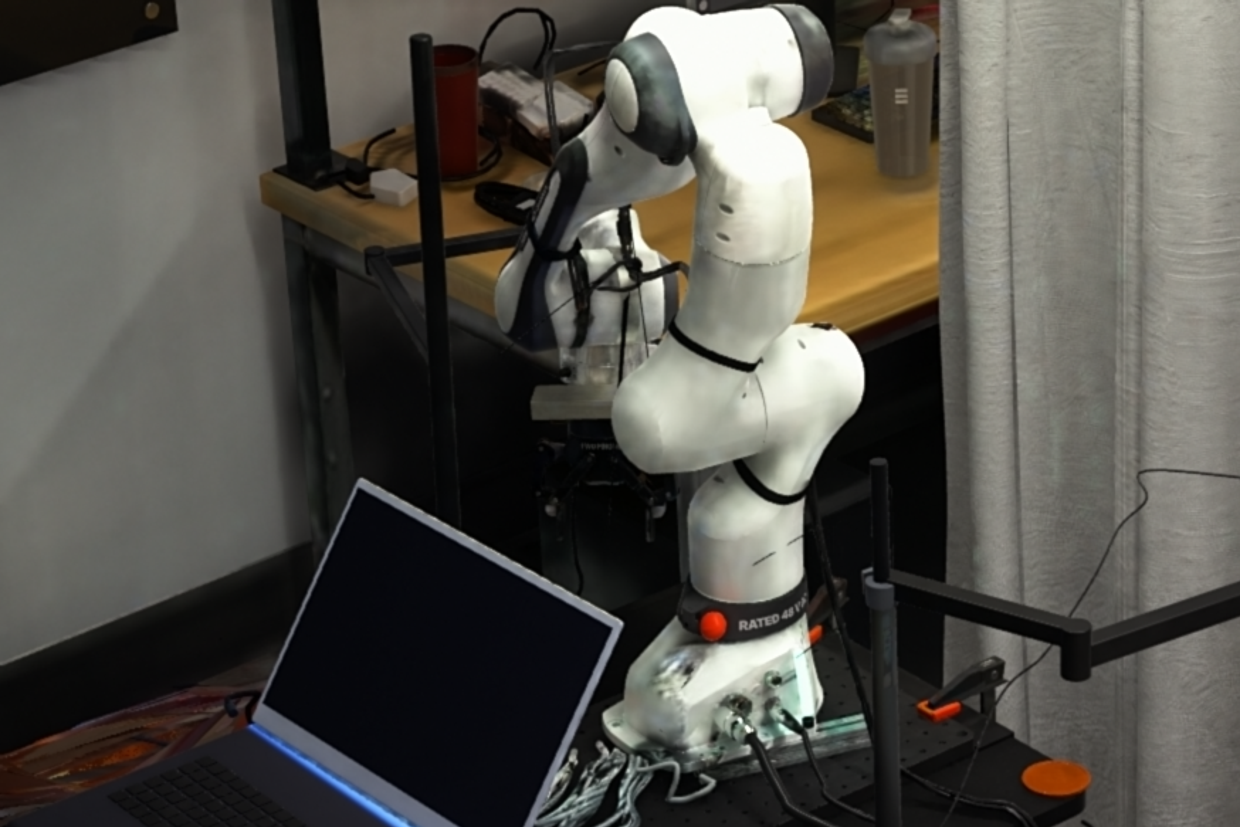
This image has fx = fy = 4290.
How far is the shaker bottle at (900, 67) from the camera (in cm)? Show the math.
Actual size ~ 22.7 cm
Opposite edges: (900, 8), (900, 177)
Size in pixels = 177 - 8 = 169 px
Depth = focal length * actual size / size in pixels = 4290 * 22.7 / 169 = 576.2 cm
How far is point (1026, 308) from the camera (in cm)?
462.2
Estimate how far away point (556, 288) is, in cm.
421.4
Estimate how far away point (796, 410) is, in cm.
406.9
